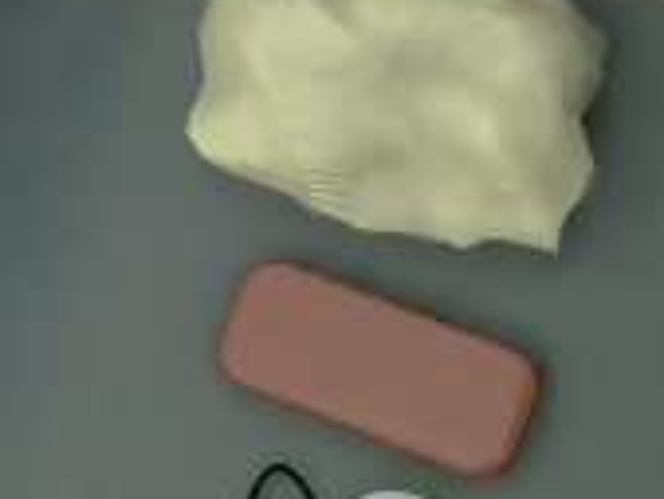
Checking: how far is the reddish rounded block at (280, 312) from my camera right now in m?
around 1.22m
From this vantage point, how far off is the surface at (273, 131) in m?
around 1.17m
What's the camera's distance to the surface at (540, 143) in m?
around 1.15m
What is the true 3D distance from the reddish rounded block at (280, 312) to the surface at (29, 29) in m?
around 0.18m
What's the distance to the surface at (170, 312) from the camera position in m?
around 1.24m
depth of the surface at (29, 29)
In m, please.
around 1.26m
